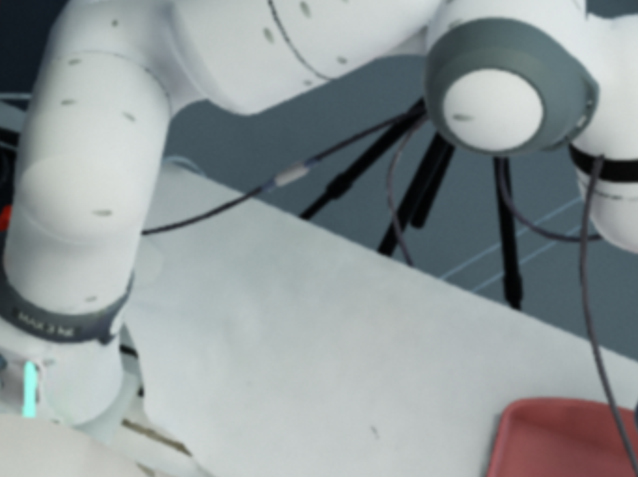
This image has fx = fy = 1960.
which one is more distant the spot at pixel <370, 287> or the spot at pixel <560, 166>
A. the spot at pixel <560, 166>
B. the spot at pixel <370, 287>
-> A.
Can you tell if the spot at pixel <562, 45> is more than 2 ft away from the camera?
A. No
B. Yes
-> B.
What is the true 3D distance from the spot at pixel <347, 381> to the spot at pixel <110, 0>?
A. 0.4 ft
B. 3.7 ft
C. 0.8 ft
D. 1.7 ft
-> D.
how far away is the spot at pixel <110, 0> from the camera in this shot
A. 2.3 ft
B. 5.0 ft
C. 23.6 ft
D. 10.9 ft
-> B.
